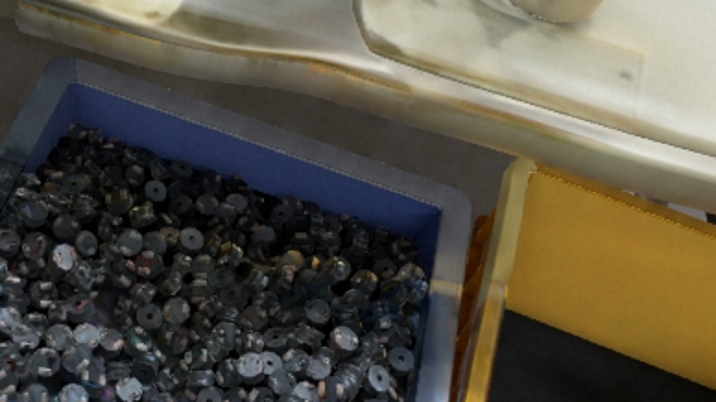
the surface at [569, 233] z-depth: 792 mm
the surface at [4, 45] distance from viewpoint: 1372 mm
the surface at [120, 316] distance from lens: 573 mm
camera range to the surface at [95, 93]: 661 mm
